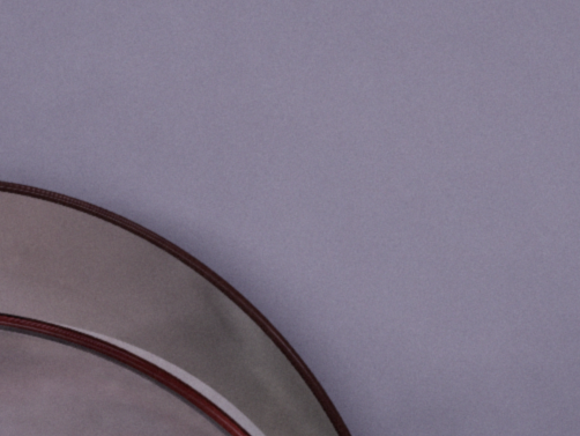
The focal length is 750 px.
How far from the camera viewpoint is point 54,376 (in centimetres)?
13.9

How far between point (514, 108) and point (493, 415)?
71mm

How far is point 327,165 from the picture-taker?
17.5 centimetres

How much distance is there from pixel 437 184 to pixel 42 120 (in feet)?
0.309

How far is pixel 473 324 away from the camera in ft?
0.554

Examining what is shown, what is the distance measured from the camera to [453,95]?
17.7cm

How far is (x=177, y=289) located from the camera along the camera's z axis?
0.492ft

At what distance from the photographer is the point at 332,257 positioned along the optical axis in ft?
0.565

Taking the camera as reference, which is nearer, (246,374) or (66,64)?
(246,374)

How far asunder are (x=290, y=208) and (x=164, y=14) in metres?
0.056

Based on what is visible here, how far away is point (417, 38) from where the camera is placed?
0.179m

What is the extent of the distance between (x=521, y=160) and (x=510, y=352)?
4.4cm

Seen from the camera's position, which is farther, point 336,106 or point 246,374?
point 336,106

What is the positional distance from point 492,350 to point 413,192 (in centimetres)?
4.0

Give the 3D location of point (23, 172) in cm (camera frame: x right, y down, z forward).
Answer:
(-6.3, -1.1, 17.8)

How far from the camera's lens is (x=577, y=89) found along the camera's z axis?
0.577 ft

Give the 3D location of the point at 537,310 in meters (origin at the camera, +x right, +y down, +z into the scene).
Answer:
(0.056, 0.021, 0.169)

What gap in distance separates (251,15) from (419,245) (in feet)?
0.223

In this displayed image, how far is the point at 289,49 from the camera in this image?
18.0cm

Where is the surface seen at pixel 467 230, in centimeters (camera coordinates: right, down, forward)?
(4.1, 0.3, 17.2)
